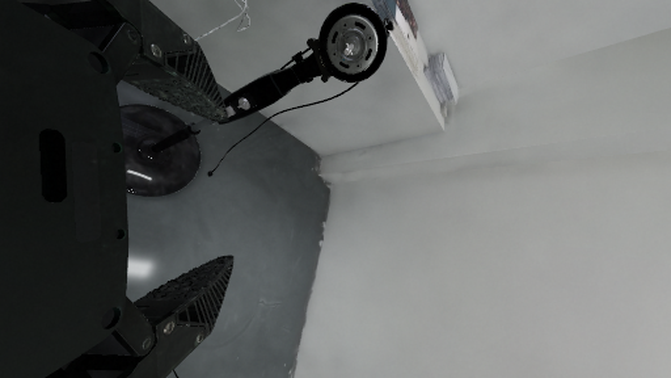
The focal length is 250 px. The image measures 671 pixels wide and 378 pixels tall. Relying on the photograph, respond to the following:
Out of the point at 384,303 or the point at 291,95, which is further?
the point at 384,303

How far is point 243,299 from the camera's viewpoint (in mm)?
1359

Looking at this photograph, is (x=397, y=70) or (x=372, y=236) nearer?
(x=397, y=70)

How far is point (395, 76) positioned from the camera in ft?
3.526

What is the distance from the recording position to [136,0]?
9.4 cm

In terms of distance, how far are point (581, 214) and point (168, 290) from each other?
1.430m

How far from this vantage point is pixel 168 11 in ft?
3.164

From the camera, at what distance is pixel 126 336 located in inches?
3.36

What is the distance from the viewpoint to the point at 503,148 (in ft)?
3.750

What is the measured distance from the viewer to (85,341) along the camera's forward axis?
6.1 centimetres

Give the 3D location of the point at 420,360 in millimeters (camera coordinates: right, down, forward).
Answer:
(409, 828, 1192)

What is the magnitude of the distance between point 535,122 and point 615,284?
688 millimetres

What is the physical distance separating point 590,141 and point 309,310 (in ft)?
5.656

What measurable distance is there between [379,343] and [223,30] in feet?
5.475

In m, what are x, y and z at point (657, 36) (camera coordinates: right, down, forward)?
(1.245, -0.591, 0.952)

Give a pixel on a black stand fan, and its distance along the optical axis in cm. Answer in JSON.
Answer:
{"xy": [344, 30], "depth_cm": 38.3}

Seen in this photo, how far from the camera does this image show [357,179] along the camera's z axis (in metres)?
1.816
